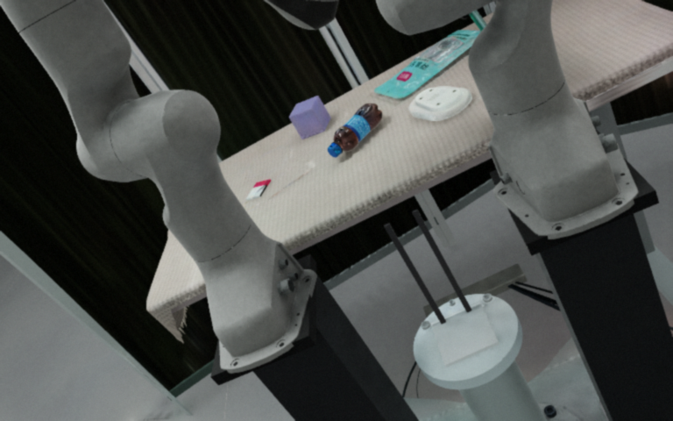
distance between the brown cola bottle at 347,140 and the purple cube at 307,125	9.1 in
point-to-point distance the teal plastic package at 430,60–the surface at 144,138	34.3 in
the purple cube at 307,125 vs the brown cola bottle at 347,140 closest	The brown cola bottle
distance camera to the teal plastic package at 430,60	56.9 in
measured depth of the surface at 314,261	40.9 in
the surface at 556,132 to the surface at 537,153 straight line	1.4 in
estimated depth of the surface at 657,346	39.2 in
